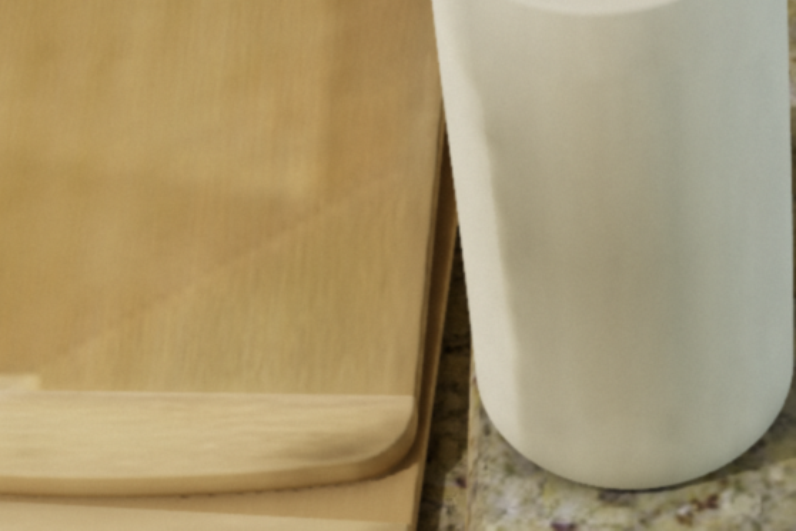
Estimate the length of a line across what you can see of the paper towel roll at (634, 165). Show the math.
Physical size ≈ 12.3 cm
Edges: (452, 169), (791, 162)
Size in pixels = √((791 − 452)² + (169 − 162)²) = 339 px
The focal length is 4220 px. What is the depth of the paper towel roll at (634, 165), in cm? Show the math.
Distance from the camera = focal length × physical size ÷ size in pixels = 4220 × 12.3 ÷ 339 = 153.1 cm
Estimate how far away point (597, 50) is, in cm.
142.0
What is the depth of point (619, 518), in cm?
161.4
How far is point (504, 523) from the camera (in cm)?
161.9
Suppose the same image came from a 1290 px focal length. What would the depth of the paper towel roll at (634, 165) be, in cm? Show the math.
Distance from the camera = focal length × physical size ÷ size in pixels = 1290 × 12.3 ÷ 339 = 46.8 cm
